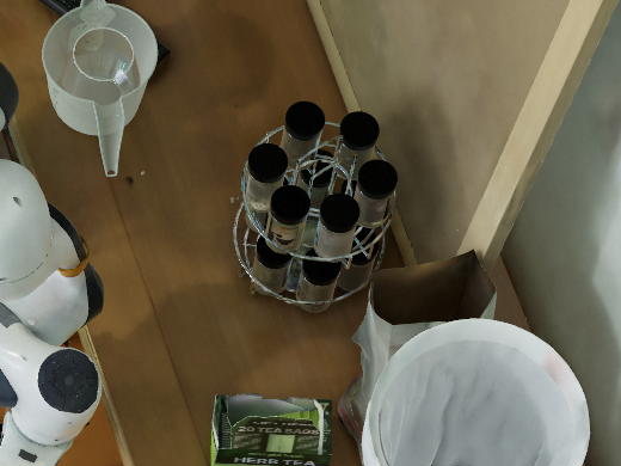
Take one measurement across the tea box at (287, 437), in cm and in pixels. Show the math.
Actual size ≈ 13.6 cm
Edge pixels: (211, 435), (331, 439)
Size in the image = √((331 - 211)² + (439 - 435)²) = 120 px
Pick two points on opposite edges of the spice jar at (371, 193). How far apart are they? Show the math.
Actual size ≈ 4.3 cm
Edge pixels: (355, 189), (392, 198)
Size in the image = √((392 - 355)² + (198 - 189)²) = 38 px
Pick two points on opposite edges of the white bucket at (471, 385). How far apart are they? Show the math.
Actual size ≈ 24.3 cm
Edge pixels: (365, 417), (588, 417)
Size in the image = 588 - 365 = 223 px
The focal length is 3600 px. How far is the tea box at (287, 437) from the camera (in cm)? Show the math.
Depth = focal length × actual size / size in the image = 3600 × 13.6 / 120 = 408.0 cm
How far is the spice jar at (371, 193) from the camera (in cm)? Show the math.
Depth = focal length × actual size / size in the image = 3600 × 4.3 / 38 = 407.4 cm
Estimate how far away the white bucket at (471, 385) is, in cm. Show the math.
Depth = focal length × actual size / size in the image = 3600 × 24.3 / 223 = 392.3 cm
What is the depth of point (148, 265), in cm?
421.4
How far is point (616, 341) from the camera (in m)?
4.052
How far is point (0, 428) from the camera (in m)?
4.066
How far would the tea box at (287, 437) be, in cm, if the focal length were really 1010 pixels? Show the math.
Depth = focal length × actual size / size in the image = 1010 × 13.6 / 120 = 114.5 cm
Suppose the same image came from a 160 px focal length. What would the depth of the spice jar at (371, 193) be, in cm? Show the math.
Depth = focal length × actual size / size in the image = 160 × 4.3 / 38 = 18.1 cm
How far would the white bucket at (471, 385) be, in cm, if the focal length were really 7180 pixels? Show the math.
Depth = focal length × actual size / size in the image = 7180 × 24.3 / 223 = 782.4 cm
